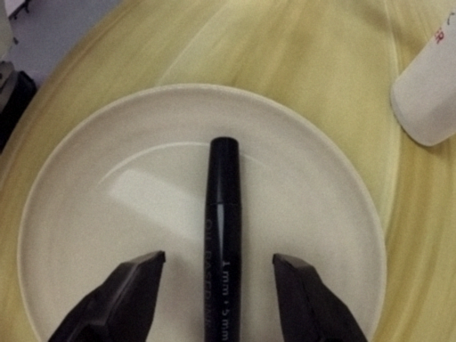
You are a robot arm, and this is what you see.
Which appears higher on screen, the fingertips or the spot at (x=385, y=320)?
the fingertips

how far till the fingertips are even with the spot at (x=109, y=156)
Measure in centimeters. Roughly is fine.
3

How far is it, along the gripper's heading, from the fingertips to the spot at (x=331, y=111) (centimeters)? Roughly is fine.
5

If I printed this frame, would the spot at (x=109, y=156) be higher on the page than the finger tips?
yes

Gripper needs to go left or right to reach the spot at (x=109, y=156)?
left

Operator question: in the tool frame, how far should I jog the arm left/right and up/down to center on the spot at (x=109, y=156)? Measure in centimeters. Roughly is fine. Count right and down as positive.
[-6, -4]

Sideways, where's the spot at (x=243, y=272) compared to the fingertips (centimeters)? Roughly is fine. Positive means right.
1

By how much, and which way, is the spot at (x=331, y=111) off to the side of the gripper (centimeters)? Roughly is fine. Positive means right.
7

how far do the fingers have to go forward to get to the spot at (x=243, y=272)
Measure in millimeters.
6

